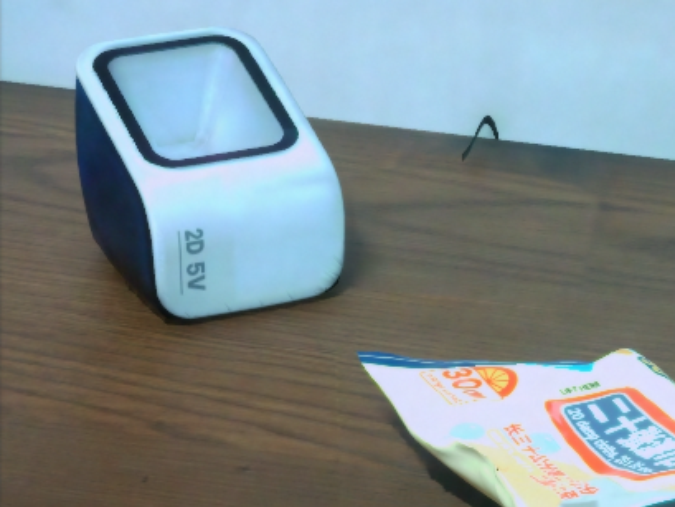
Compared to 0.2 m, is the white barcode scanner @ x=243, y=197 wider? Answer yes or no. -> no
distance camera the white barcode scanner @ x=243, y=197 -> 1.32 m
